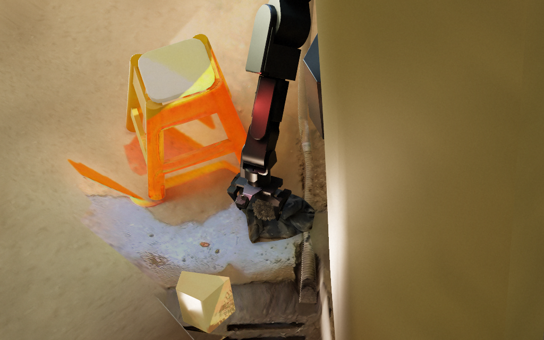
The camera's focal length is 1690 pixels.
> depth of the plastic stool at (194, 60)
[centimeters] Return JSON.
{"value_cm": 415}
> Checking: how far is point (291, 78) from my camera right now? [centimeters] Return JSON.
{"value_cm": 403}
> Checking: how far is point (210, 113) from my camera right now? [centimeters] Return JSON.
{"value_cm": 414}
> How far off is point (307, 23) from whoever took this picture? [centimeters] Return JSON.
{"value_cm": 402}
